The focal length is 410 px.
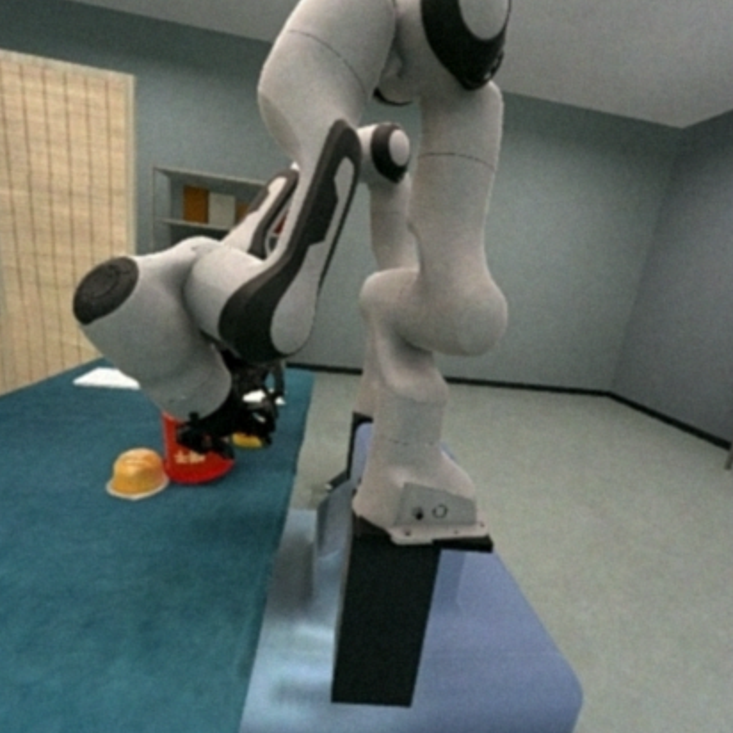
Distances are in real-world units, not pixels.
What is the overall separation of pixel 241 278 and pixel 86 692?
39.1 centimetres

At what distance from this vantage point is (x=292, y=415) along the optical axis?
1083 mm

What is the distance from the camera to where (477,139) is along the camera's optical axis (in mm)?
524

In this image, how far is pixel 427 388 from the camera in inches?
23.42

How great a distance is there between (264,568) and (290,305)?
1.145ft

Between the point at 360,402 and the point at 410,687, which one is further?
the point at 360,402

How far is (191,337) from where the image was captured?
42.6cm

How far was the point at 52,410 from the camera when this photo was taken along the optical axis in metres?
0.933

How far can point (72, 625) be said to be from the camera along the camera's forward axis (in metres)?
0.414

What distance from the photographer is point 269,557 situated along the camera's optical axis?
0.545m

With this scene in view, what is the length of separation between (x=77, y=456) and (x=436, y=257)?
0.716 m

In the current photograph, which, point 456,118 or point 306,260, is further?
point 456,118

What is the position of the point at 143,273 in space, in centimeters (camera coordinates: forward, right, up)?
(37.4, -19.9, 8.3)

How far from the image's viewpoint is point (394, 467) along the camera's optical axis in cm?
61.2

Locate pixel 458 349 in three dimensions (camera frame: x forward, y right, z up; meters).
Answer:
(0.526, 0.117, 0.021)

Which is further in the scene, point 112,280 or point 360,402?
point 360,402

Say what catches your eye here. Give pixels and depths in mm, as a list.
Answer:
- small orange snack cup [136,483]: 649 mm

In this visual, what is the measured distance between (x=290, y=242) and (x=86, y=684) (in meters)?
0.439
